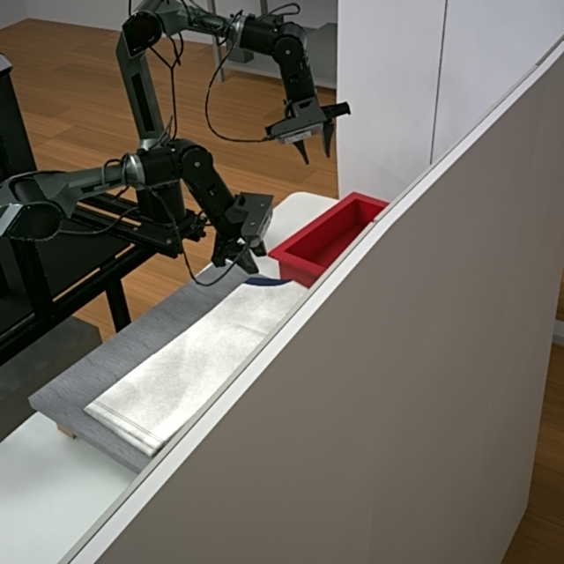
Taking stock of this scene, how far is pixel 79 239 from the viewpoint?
1719 millimetres

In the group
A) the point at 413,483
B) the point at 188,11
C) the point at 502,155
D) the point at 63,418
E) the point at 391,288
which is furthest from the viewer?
the point at 188,11

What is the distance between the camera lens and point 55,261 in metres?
1.655

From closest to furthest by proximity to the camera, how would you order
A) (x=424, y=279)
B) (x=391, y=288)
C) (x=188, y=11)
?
(x=391, y=288), (x=424, y=279), (x=188, y=11)

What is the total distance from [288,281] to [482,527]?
628 mm

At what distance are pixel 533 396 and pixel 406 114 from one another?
68.5 centimetres

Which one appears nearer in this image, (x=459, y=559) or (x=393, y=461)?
(x=393, y=461)

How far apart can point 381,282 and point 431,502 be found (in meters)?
0.593

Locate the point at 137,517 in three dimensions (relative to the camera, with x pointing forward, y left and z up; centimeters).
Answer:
(46.2, 8.4, -13.7)

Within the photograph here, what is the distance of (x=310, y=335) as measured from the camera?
0.607 m

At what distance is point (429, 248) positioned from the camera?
79.9cm

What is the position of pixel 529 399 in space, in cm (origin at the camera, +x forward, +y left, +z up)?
(161.8, -50.3, -23.9)

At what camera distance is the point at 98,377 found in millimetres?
1263

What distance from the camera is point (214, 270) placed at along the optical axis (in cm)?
148.0

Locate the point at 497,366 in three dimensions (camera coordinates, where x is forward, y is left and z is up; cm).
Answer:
(128.0, -34.7, -13.5)

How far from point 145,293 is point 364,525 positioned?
2.021m

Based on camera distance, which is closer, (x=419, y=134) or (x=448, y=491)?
(x=448, y=491)

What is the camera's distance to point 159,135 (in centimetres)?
152.5

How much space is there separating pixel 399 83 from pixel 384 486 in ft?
3.633

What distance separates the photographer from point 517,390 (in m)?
1.493

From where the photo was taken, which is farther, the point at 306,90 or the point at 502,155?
the point at 306,90

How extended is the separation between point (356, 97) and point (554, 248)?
0.767 m

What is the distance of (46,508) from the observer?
1.155m
